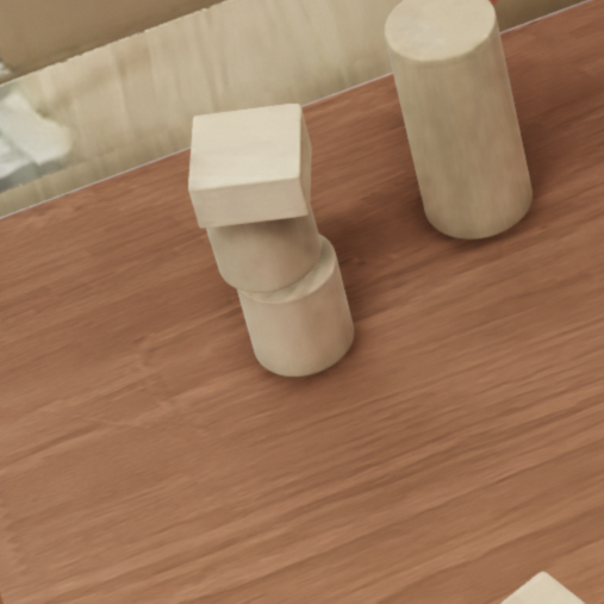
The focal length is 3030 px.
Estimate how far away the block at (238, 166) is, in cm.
82.0
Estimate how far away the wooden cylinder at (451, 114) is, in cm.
84.6
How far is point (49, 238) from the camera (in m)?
0.896
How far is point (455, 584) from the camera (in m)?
0.771
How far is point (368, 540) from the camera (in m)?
0.787
